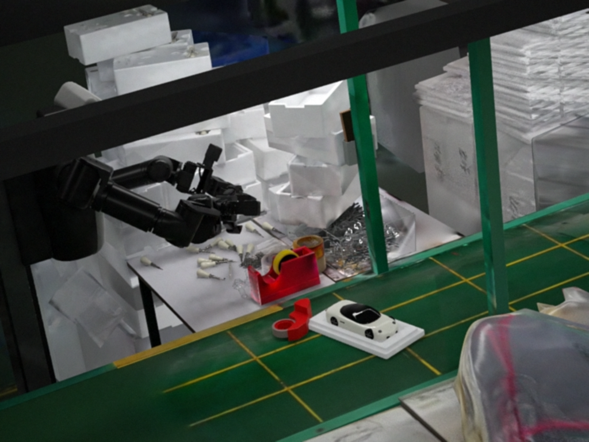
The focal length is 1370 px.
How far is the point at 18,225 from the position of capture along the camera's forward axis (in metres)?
3.788

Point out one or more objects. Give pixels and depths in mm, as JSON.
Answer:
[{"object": "white foam box", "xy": [148, 30], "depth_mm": 4752}, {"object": "white model car", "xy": [380, 338], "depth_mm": 3786}]

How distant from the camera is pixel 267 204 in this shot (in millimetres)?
4754

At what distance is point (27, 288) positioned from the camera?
152.69 inches

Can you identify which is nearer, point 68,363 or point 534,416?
point 534,416

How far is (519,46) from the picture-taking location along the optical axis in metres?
5.141

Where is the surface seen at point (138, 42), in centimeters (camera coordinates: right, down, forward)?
(-54.0, -61.6, 474.7)

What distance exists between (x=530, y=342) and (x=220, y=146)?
151.6cm

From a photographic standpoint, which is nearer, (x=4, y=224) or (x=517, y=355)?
(x=517, y=355)

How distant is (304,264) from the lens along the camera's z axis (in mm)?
4130

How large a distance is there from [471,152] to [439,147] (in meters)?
0.190

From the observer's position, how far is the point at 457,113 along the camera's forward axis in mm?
5472

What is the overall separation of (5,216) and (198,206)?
0.537 metres

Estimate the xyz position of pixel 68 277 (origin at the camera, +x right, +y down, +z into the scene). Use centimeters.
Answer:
(-85.2, 21.4, 517.9)

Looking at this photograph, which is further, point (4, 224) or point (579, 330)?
point (4, 224)

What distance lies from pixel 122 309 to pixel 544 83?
5.948ft

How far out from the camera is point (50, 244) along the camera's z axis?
12.662ft

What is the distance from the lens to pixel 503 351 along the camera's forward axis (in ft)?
11.098
